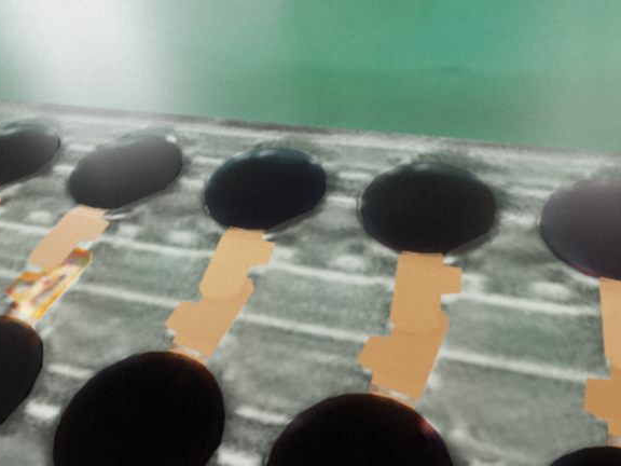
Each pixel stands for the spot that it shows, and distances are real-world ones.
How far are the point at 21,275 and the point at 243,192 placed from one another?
0.07 meters

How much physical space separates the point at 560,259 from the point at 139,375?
0.387 ft

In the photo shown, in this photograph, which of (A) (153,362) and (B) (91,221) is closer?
(A) (153,362)

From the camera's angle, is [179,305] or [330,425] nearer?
[330,425]

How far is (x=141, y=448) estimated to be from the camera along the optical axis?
0.461 feet

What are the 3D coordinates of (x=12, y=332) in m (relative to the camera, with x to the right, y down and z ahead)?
(-0.084, 0.028, 0.170)

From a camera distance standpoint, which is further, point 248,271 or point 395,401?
point 248,271

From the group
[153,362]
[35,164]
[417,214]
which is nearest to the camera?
[153,362]

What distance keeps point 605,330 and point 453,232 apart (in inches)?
1.93

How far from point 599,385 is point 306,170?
0.11 m

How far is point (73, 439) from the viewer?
0.14m

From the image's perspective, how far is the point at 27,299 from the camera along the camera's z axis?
177 mm

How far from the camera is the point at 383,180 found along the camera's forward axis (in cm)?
19.7

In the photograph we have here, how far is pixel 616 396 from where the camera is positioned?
135 mm

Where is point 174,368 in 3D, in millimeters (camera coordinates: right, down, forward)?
(-35, 35, 155)

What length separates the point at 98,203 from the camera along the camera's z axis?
0.21 metres

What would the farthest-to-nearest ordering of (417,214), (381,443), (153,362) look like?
(417,214)
(153,362)
(381,443)

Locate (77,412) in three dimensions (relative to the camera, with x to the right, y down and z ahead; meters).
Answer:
(-0.058, 0.044, 0.149)

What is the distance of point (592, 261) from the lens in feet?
0.54

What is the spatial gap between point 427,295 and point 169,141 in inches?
4.65

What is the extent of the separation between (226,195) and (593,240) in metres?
0.11

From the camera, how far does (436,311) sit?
0.16 m

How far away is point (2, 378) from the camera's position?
0.16 m
